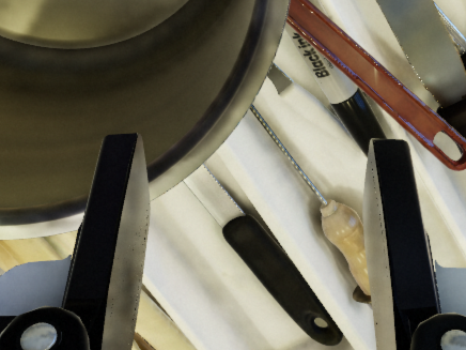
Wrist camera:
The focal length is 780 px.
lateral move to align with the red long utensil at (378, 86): right 0.061 m
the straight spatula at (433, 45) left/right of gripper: right
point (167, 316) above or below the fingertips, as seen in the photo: below
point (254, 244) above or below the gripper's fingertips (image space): below
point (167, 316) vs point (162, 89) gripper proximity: point (162, 89)
